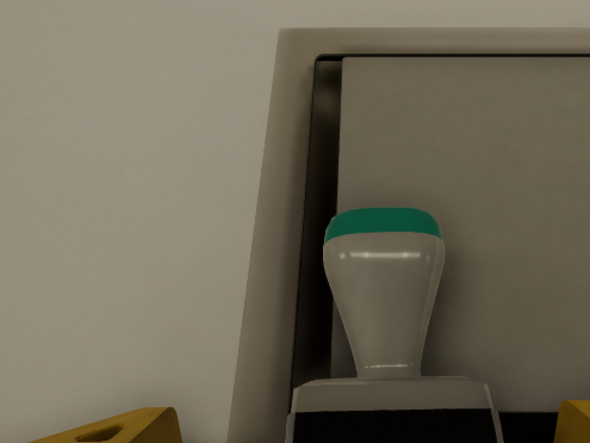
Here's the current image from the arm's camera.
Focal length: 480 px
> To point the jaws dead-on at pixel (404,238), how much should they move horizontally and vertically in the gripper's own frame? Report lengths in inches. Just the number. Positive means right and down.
[0.3, -1.1]
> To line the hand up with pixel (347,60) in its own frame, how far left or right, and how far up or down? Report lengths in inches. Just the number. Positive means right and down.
[-0.2, -2.3]
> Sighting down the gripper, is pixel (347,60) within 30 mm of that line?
No
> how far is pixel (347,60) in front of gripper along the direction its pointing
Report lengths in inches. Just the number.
3.7
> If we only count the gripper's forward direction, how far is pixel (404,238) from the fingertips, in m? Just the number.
0.022
